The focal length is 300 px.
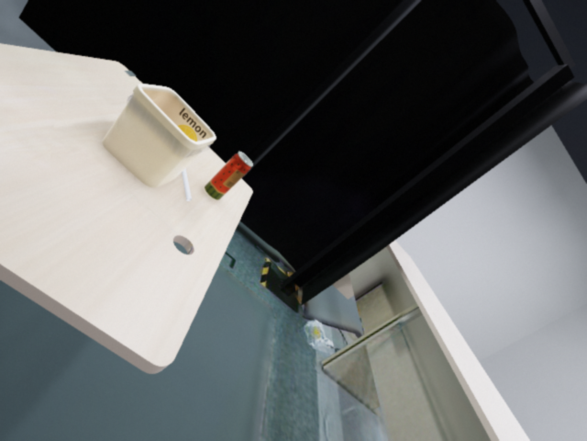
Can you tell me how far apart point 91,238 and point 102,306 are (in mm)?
116

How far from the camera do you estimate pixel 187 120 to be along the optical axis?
727 millimetres

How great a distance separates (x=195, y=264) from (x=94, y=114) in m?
0.42

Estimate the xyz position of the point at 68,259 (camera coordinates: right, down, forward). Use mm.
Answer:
(-305, 53, 402)

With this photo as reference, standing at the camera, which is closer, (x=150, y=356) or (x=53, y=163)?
(x=150, y=356)

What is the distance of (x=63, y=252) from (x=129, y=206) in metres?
0.17

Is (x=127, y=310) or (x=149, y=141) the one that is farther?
(x=149, y=141)

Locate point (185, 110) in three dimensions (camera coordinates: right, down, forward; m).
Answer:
(-0.261, -0.265, 0.719)

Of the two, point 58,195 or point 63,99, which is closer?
point 58,195

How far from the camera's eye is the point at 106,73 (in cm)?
84.4

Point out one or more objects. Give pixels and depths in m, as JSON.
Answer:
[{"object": "red soda can", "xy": [216, 191], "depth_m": 0.811}, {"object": "small cream bin", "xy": [159, 129], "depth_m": 0.589}]

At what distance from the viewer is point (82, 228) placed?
1.479ft

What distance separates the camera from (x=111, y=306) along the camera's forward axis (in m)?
0.41

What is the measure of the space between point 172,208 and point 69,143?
0.22m

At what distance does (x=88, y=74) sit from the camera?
2.503 feet

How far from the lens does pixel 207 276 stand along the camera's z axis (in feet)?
1.97

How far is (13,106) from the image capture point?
0.51 metres

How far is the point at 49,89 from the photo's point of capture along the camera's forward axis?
605mm
